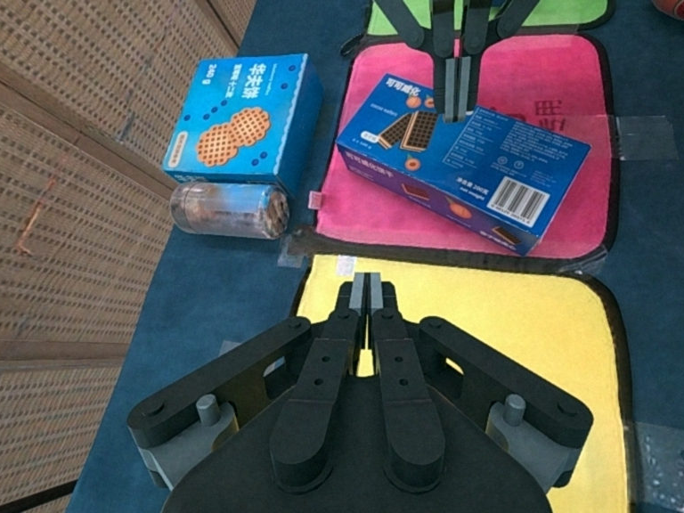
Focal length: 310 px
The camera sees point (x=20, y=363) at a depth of 759 mm.
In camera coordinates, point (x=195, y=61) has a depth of 912 mm.
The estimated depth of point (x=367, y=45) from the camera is 418 mm.
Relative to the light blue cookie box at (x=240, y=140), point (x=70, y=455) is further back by 571 mm.
